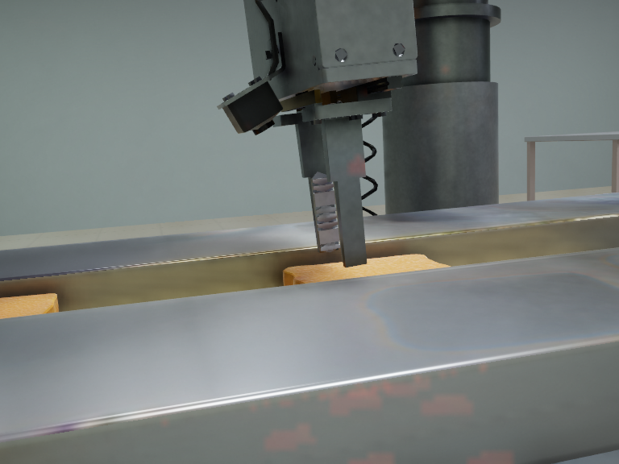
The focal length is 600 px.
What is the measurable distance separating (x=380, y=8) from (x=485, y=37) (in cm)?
59.9

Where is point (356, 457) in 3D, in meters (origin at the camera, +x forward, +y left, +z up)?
(0.172, -0.013, -0.064)

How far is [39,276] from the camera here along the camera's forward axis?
34.2cm

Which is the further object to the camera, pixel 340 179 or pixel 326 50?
pixel 340 179

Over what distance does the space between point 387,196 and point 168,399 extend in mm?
710

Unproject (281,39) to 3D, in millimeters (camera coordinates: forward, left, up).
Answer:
(298, 14, 95)

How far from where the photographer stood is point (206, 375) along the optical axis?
17.8 cm

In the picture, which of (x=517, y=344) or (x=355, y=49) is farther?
(x=355, y=49)

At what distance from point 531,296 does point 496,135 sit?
23.96 inches

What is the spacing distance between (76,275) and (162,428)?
8.45 inches

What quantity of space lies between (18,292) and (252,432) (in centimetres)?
23.2

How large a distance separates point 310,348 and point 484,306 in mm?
76

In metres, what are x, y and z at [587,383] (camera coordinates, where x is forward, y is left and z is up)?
(0.189, -0.087, -0.047)

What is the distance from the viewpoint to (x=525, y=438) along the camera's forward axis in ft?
0.610

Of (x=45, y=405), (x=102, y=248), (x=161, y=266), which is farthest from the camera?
(x=102, y=248)

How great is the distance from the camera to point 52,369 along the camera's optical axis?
190mm

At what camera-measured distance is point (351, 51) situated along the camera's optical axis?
24.7cm

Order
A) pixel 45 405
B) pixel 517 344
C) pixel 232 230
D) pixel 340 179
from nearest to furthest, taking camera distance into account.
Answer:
pixel 45 405 < pixel 517 344 < pixel 340 179 < pixel 232 230

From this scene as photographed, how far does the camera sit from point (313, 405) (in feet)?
0.545

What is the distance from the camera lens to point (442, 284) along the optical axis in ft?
0.880

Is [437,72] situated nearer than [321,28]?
No

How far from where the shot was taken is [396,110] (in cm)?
80.2

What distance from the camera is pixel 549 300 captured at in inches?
9.26
